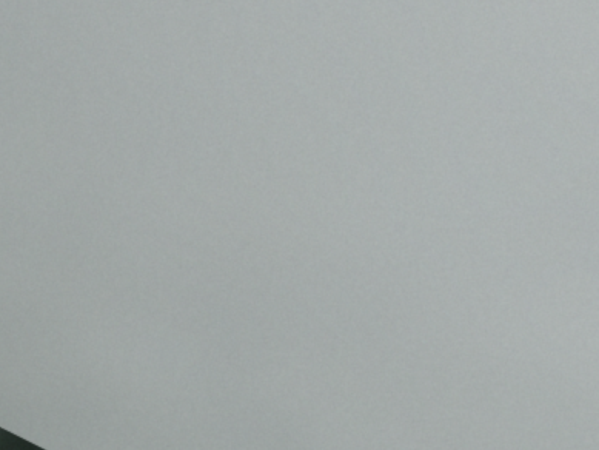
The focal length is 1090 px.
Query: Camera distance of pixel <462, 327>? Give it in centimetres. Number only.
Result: 77.6
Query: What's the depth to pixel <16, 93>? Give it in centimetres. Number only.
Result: 73.8
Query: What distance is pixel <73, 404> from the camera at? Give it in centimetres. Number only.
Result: 100.1
